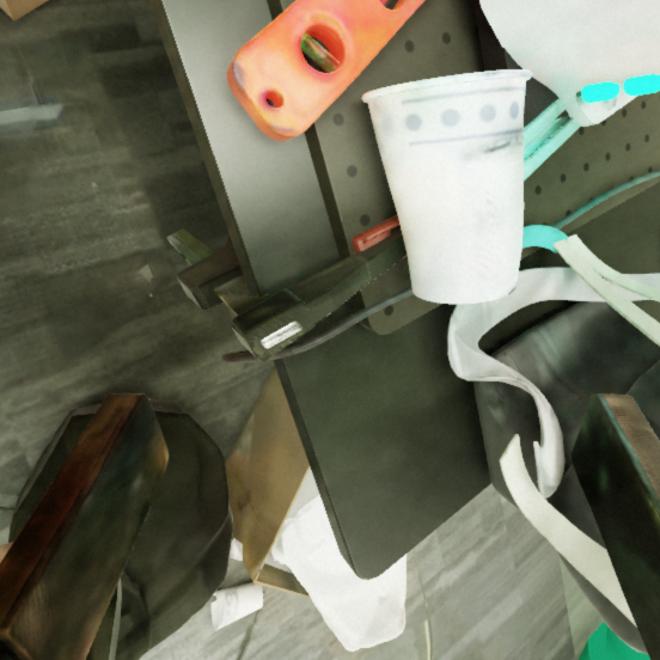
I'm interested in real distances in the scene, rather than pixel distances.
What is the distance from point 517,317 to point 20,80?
87.3cm

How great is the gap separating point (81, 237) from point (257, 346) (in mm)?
810

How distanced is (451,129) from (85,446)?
14.7 cm

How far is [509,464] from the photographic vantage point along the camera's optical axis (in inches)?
8.46

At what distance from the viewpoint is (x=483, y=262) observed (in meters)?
0.19

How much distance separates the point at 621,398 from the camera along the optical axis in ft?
0.29

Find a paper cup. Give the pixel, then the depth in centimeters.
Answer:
(462,128), 16.2 centimeters

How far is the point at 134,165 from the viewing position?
34.08 inches

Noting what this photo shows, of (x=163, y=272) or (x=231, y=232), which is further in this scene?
(x=163, y=272)

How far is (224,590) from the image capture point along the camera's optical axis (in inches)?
47.68

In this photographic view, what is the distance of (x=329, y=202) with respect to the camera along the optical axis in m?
0.23

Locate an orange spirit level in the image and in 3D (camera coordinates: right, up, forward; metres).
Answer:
[344, 2], at (0.007, 0.141, 0.175)

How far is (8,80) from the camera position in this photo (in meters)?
0.75

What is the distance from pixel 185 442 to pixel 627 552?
798mm

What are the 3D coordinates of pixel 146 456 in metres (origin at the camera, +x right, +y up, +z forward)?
(-0.034, -0.021, 0.103)

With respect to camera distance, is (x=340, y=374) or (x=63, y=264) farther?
(x=63, y=264)

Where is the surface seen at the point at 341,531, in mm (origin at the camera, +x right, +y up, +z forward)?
(10, -105, 299)

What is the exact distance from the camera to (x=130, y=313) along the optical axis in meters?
0.95

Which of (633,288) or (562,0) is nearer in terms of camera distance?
(562,0)
